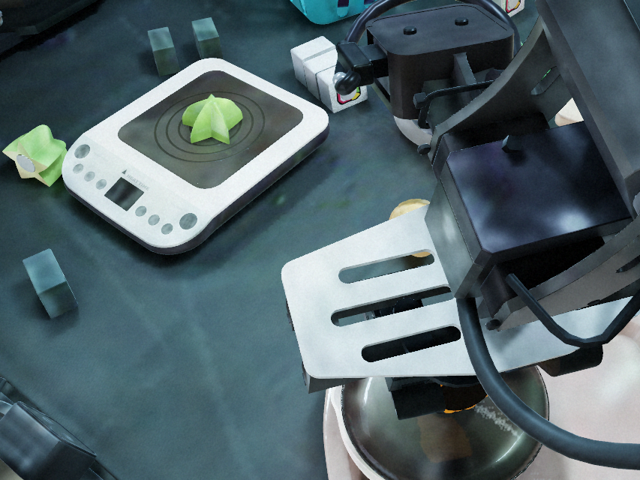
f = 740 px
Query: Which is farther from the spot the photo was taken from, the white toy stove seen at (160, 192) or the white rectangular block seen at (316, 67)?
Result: The white rectangular block.
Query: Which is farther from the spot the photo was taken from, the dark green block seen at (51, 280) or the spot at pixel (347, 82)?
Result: The dark green block seen at (51, 280).
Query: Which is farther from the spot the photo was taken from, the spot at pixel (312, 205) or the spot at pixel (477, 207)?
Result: The spot at pixel (312, 205).
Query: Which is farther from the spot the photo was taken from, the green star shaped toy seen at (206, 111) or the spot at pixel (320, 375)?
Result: The green star shaped toy seen at (206, 111).
